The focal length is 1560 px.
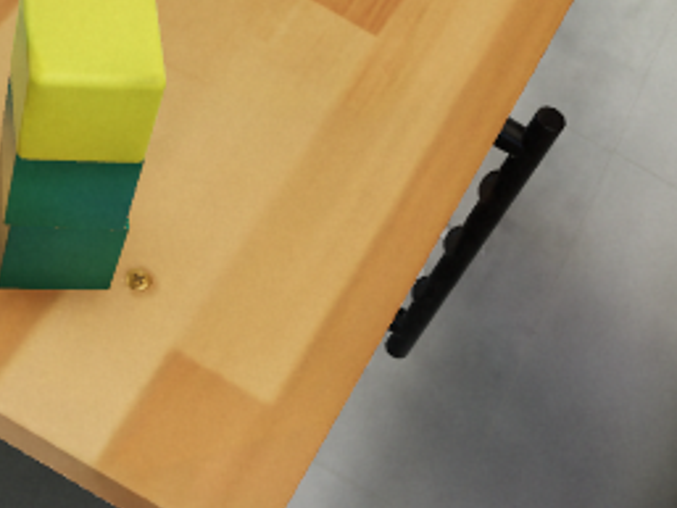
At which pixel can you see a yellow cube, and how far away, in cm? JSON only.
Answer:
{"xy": [98, 35], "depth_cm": 33.2}

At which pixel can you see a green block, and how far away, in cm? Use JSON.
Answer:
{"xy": [90, 269], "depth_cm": 39.1}

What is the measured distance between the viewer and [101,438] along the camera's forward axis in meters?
0.38

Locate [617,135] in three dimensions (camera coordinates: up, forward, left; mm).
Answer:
(98, 1318, -231)

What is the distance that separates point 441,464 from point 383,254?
2.203 ft

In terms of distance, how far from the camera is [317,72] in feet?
1.53

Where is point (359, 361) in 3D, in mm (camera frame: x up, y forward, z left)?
(-29, 413, -6)

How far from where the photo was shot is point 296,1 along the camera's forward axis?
479mm

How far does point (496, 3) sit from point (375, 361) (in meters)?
0.64

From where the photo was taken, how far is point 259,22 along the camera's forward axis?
47.0cm

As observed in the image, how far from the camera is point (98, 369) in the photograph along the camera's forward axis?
0.39m

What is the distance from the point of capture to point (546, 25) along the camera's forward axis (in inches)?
19.93

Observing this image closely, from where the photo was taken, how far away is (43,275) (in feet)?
1.28

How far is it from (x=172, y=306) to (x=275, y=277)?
31 millimetres

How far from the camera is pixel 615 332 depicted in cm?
120.0
